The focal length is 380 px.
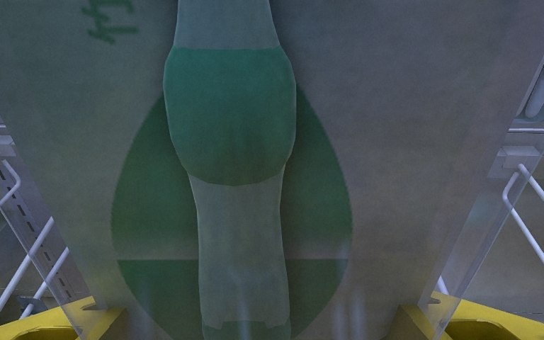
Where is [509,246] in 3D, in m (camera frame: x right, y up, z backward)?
(0.299, -0.097, -0.472)

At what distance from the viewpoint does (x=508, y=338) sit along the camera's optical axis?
0.065 m

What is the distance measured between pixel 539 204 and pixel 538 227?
0.125 ft

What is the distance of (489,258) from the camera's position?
0.486 metres

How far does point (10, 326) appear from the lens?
0.068 meters

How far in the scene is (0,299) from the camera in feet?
0.842

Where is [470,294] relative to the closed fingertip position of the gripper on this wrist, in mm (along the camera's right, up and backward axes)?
(284, -145, -440)

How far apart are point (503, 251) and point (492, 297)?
0.321 feet

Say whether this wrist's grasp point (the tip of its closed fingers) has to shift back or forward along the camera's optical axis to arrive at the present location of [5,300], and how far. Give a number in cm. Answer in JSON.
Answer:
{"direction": "forward", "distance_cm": 16.5}

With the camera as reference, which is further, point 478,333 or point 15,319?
point 15,319

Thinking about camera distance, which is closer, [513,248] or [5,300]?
[5,300]

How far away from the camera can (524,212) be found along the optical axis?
0.437 metres

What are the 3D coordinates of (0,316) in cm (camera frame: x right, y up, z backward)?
(-41.7, -22.6, -57.6)

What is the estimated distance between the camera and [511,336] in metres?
0.064

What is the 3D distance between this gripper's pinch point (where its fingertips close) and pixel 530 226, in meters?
0.474

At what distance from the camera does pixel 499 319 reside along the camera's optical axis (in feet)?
0.226

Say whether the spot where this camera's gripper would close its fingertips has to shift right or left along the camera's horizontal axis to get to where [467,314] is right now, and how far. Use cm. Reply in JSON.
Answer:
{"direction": "right", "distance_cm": 3.9}

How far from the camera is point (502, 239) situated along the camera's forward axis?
465mm

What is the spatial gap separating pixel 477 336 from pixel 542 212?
45.6 cm

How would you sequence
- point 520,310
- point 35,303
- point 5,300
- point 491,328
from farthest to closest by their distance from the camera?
point 520,310
point 35,303
point 5,300
point 491,328

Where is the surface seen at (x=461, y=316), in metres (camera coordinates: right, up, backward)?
(0.035, -0.027, -0.070)

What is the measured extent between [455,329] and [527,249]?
1.639 ft

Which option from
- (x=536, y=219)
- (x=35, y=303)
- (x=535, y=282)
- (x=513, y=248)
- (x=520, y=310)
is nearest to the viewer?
(x=35, y=303)

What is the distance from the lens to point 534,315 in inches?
21.76

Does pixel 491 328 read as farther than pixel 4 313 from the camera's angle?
No
